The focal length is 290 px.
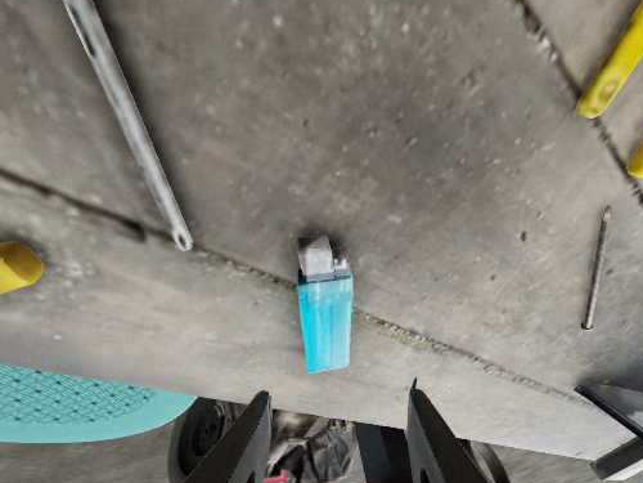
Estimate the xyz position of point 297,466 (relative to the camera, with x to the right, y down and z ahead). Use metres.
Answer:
(-0.064, 0.746, 0.977)

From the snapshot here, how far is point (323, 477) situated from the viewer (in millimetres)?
955

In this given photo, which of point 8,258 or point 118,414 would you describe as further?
point 118,414

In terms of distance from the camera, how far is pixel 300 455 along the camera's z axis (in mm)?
976

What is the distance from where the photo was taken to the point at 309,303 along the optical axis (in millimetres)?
127

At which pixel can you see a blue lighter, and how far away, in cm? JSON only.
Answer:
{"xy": [326, 285], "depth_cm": 12.3}

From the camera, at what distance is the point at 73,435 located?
41.6cm

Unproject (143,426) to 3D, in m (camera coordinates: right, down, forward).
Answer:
(-0.237, 0.254, 0.428)

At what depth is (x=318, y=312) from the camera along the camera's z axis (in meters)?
0.131

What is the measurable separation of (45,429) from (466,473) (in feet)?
1.755

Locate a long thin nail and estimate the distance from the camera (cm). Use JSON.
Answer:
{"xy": [601, 256], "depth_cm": 15.1}

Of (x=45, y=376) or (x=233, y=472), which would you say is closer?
(x=233, y=472)

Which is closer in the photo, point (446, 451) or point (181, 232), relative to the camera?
point (446, 451)

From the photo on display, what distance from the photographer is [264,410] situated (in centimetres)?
8.5

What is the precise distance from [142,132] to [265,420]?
93 mm

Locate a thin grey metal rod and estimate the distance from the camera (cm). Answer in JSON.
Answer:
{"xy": [131, 130], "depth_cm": 9.2}

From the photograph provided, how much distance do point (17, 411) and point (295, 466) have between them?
2.812ft

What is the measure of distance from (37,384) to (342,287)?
0.424 meters

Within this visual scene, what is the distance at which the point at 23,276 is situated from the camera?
108mm

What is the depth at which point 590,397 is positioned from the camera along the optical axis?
0.230 m
